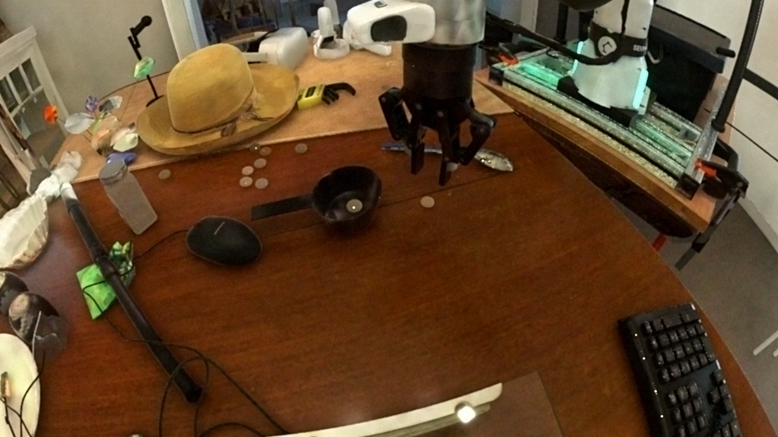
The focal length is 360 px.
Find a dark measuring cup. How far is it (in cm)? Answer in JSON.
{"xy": [348, 184], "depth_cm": 47.8}
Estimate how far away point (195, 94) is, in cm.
58.5
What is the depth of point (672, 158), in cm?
43.3
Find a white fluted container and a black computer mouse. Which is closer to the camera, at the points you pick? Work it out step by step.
White fluted container: at (13, 246), depth ≈ 47.0 cm
Black computer mouse: at (231, 242), depth ≈ 41.1 cm
Compare the depths: 41.1 < 47.0
Answer: black computer mouse
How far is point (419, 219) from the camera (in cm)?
44.8
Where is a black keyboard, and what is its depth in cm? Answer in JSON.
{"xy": [690, 397], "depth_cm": 19.3}
